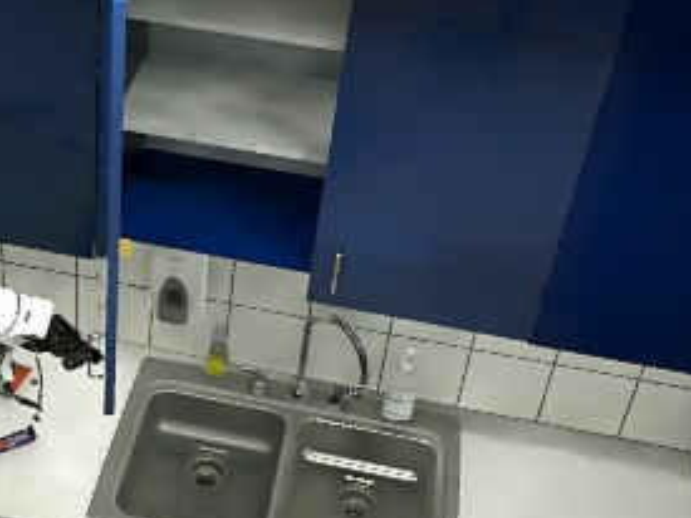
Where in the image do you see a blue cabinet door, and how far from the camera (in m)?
(116, 41), 1.660 m

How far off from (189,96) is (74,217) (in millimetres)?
349

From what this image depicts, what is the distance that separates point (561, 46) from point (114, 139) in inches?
31.53

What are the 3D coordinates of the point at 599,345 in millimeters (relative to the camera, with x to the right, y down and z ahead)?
(501, 171, 2447)

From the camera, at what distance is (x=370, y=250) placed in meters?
2.368

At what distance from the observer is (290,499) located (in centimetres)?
292.1

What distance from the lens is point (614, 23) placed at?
2.028 meters

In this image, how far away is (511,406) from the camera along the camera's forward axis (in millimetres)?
3080

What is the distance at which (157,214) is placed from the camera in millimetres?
2503

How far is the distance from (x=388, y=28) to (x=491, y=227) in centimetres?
46.0

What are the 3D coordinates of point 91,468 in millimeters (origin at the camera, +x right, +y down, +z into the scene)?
(-600, 497, 2758)

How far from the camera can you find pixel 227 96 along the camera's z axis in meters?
2.435

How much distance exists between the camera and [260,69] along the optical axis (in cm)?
254.5

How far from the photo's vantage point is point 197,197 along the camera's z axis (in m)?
2.573

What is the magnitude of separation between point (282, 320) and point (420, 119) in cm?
96.5
